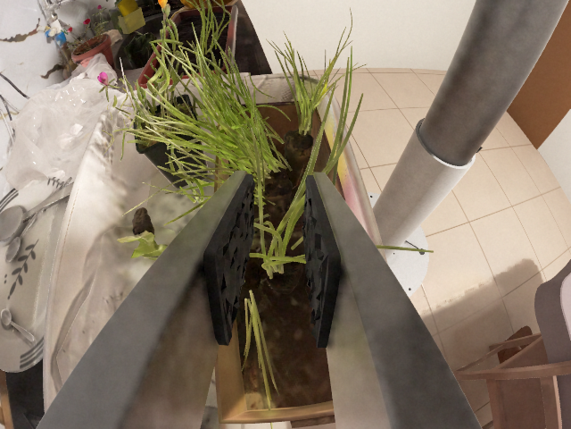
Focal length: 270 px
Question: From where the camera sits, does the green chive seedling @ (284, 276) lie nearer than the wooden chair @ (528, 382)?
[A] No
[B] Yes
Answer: [B] Yes

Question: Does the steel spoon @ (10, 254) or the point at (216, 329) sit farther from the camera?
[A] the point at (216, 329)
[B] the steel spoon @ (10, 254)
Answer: [B] the steel spoon @ (10, 254)

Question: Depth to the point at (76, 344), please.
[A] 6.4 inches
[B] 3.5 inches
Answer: [A] 6.4 inches

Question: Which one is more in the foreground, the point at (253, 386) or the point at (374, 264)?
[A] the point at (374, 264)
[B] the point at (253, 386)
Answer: [A] the point at (374, 264)

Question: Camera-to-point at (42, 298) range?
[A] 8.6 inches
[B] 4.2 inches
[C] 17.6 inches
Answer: [A] 8.6 inches

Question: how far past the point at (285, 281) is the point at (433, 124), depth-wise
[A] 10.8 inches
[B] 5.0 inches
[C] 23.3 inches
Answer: [A] 10.8 inches

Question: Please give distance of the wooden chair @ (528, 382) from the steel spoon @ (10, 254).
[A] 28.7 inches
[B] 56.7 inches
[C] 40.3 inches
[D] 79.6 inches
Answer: [B] 56.7 inches

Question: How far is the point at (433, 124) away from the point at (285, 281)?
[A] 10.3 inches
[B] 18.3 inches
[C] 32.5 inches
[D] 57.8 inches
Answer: [B] 18.3 inches

